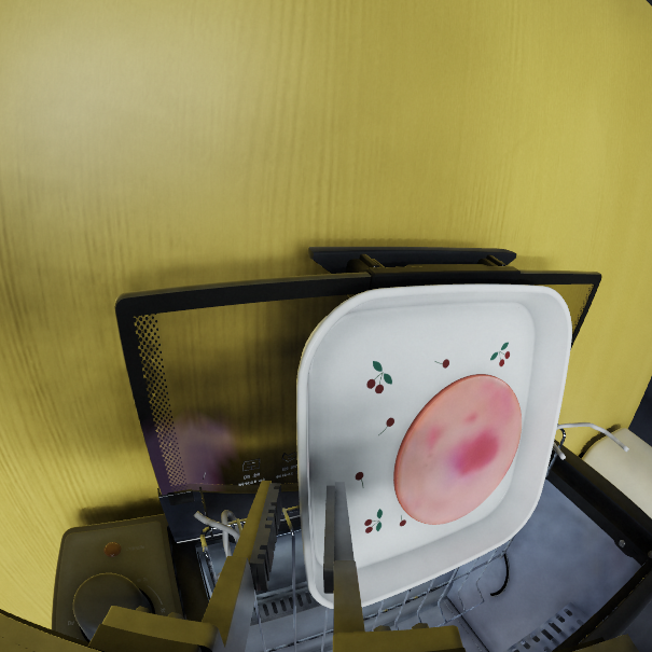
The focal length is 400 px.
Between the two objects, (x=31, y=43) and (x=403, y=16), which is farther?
(x=403, y=16)

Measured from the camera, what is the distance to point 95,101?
126 millimetres

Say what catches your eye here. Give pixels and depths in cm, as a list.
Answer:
- pink ham slice [467, 441]: 18.2 cm

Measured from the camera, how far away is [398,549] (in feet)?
0.600

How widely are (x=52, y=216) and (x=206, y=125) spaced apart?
2.93 inches

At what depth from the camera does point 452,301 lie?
0.160 metres

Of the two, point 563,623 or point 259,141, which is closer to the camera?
point 259,141

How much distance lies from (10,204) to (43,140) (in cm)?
2.9

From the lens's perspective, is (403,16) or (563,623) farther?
(563,623)

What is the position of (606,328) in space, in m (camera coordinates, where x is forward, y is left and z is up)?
(0.346, -0.289, 0.003)

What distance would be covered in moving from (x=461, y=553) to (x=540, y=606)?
169mm

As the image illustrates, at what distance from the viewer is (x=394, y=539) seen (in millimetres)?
180

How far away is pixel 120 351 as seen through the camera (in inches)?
6.77

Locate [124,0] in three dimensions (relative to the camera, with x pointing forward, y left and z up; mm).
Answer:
(111, 82, 133)

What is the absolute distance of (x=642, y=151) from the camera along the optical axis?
0.269m

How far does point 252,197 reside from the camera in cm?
17.0

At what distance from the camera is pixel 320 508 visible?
6.24 inches

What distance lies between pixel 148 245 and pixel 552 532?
0.328 m
